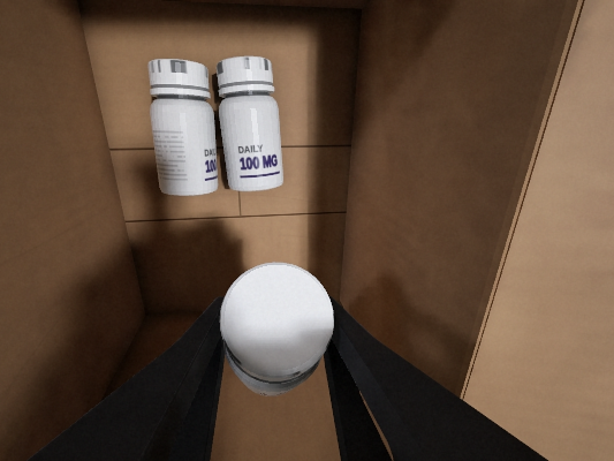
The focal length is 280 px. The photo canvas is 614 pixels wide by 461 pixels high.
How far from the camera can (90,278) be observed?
15.8cm

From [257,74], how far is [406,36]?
0.080 m

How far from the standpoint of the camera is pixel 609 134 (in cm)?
8.3

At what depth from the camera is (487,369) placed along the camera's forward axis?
114mm

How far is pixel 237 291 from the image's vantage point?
0.279 feet

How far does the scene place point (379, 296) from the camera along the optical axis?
0.189m

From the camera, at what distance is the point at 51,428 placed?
12.1cm

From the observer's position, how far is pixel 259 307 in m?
0.083

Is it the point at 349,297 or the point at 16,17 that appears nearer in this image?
the point at 16,17

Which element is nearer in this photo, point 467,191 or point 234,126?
point 467,191

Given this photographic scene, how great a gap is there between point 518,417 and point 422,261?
7.0 cm

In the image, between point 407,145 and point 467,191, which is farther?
point 407,145

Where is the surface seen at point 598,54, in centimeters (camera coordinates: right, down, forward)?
(7.2, -4.4, 7.7)

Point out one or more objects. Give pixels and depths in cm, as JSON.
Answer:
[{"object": "white jar", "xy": [250, 125], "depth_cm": 16.7}]

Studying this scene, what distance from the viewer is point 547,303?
0.102 metres

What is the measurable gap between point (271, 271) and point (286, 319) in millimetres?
16

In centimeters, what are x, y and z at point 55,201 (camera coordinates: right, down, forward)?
(-12.8, -1.5, 13.2)

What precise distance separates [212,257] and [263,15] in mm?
179
